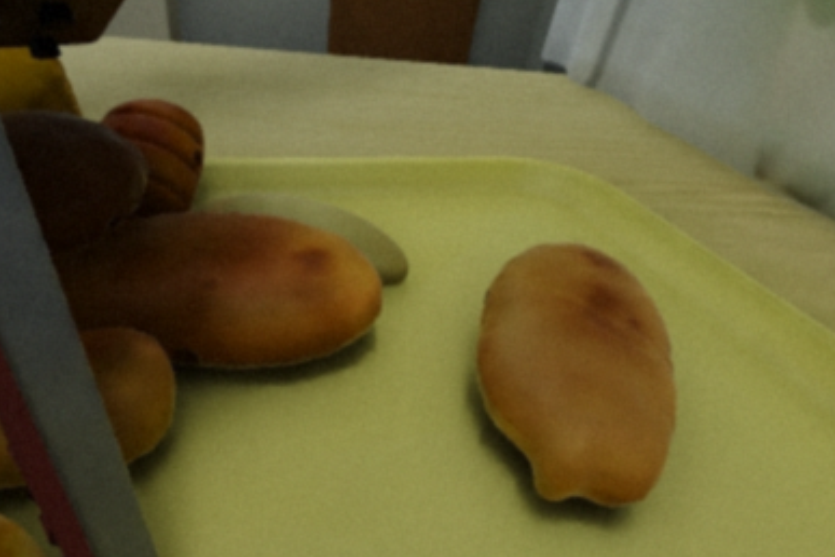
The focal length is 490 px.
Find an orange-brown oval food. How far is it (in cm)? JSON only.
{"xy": [572, 422], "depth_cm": 7.6}
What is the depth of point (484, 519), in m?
0.080
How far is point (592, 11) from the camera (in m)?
0.352
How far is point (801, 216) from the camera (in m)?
0.203
